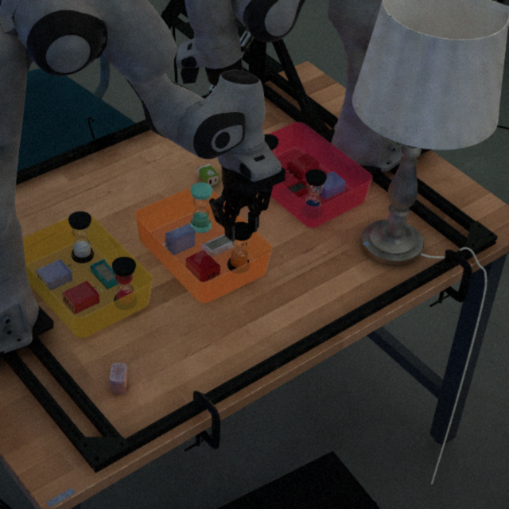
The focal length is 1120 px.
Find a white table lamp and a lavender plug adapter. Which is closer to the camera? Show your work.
White table lamp: at (453, 98), depth ≈ 196.2 cm
Lavender plug adapter: at (49, 277), depth ≈ 219.3 cm
Compare the depths: 196.2 < 219.3
Closer to the camera: white table lamp
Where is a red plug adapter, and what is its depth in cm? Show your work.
Position in the image: (73, 297)
Opposite edges: (65, 304), (96, 290)
Span in pixels = √((96 - 65)² + (304 - 290)²) = 34 px
True span ≈ 6.5 cm
Depth = focal length × true span / span in pixels = 1120 × 6.5 / 34 = 214.1 cm
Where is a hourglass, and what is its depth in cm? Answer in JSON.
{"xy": [313, 198], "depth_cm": 238.1}
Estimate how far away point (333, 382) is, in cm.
307.7
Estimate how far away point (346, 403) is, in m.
3.03
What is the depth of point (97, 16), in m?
1.68
